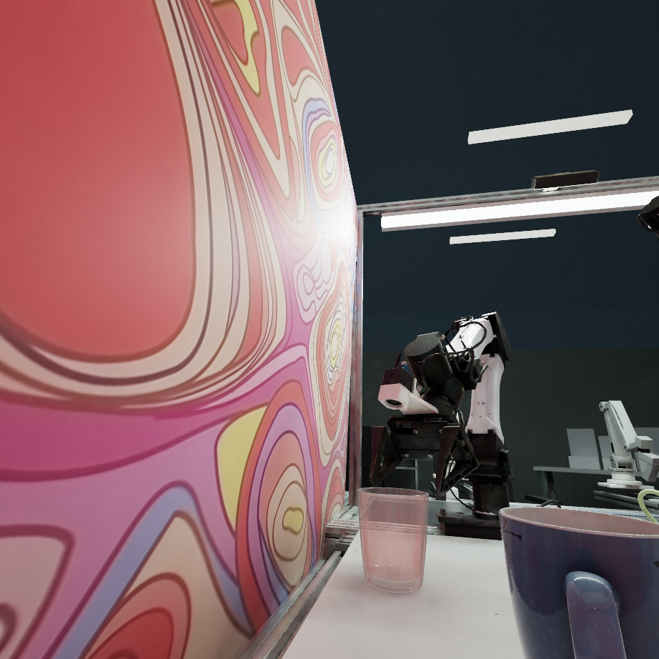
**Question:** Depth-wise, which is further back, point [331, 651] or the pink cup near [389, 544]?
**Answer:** the pink cup near [389, 544]

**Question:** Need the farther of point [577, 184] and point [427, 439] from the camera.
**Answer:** point [577, 184]

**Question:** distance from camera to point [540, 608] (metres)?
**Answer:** 0.150 meters

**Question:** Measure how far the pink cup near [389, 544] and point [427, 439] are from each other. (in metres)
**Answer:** 0.156 meters

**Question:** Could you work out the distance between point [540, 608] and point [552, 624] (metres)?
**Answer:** 0.006 meters

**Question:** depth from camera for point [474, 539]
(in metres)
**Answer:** 0.546 meters

